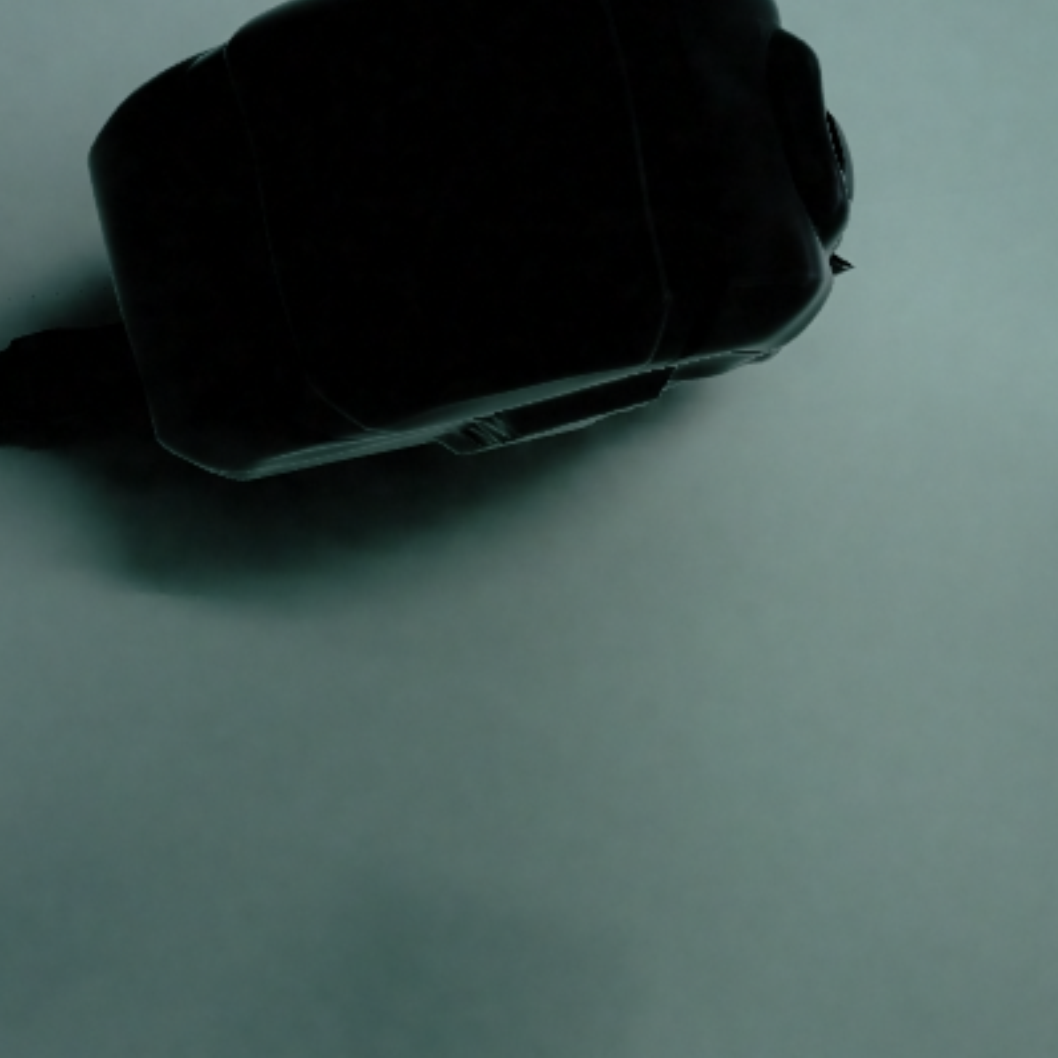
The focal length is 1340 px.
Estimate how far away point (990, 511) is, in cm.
24.1
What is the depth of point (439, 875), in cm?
20.5
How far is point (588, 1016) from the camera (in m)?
0.213
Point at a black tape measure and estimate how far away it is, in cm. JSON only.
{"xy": [634, 123], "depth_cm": 12.7}
